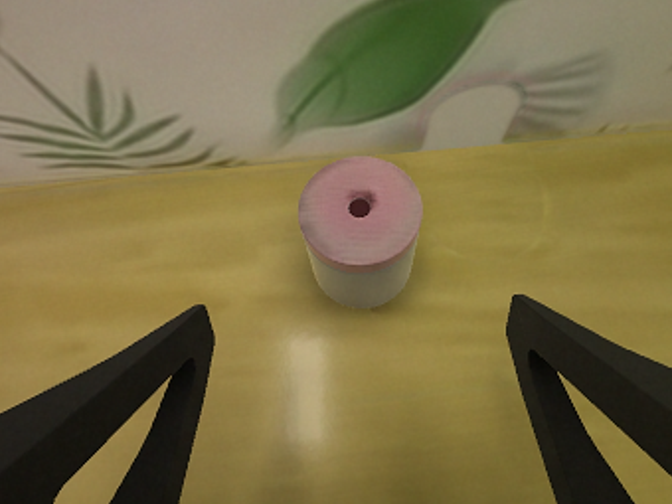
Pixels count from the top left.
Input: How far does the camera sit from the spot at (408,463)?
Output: About 6.7 inches
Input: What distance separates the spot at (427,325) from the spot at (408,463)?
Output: About 2.3 inches
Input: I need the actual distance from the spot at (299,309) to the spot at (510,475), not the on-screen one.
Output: About 4.3 inches
